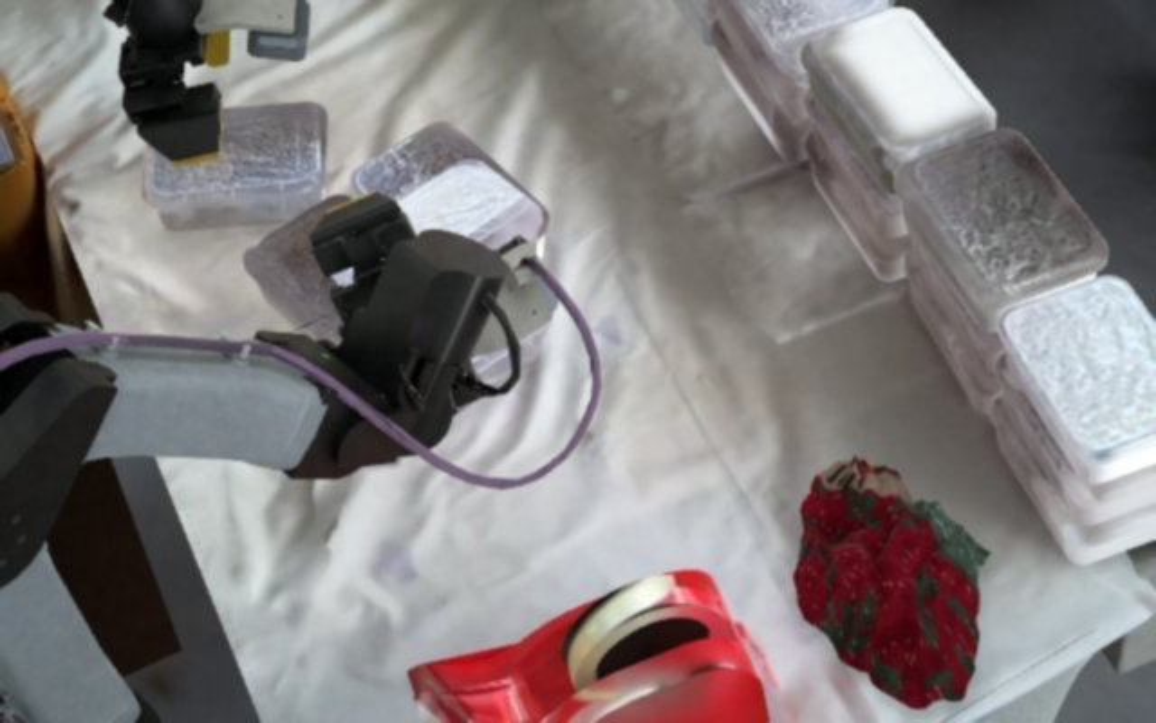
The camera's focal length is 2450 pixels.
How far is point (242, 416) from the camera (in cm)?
130.6
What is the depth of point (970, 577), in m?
1.575
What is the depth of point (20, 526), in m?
1.192
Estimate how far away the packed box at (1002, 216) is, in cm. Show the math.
Physical size ≈ 9.8 cm
Endpoints: (935, 265), (1057, 178)
Size in the image = sqrt((1057 - 935)^2 + (265 - 178)^2) = 150 px
Distance = focal length * physical size / size in the image = 2450 * 9.8 / 150 = 160.1 cm
